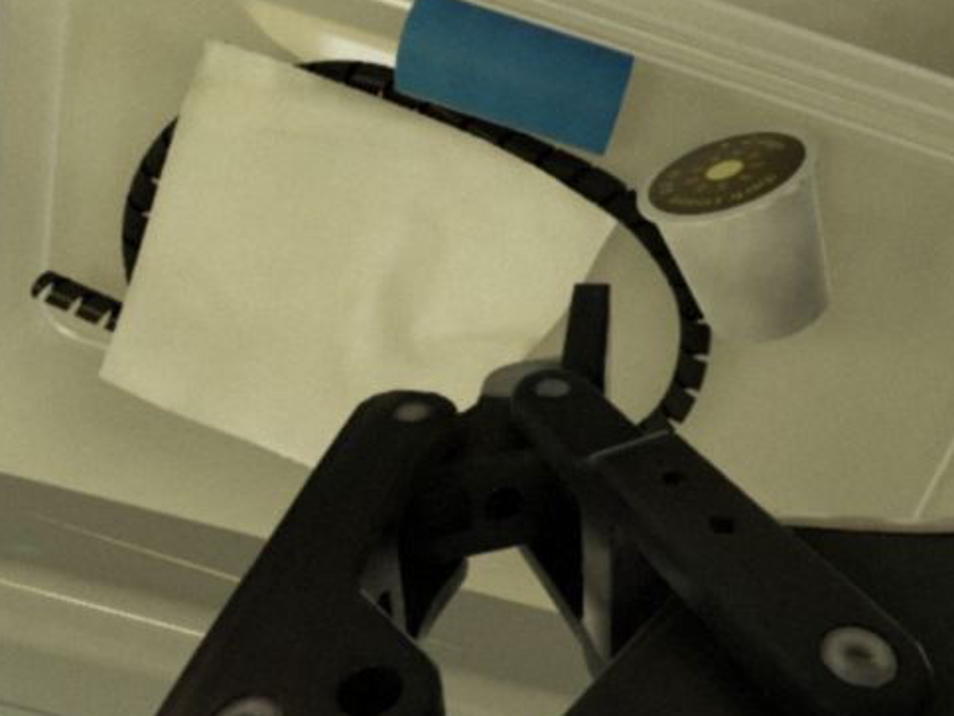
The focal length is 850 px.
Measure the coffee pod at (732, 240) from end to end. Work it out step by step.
Actual size ≈ 5.9 cm
Edges: (724, 134), (741, 342)
Size in pixels = √((741 − 724)² + (342 − 134)²) = 209 px
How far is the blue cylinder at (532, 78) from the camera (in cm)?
21.7
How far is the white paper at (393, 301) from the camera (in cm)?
25.4
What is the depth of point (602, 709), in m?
0.073
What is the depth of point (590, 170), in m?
0.247
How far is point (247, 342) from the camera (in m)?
0.265
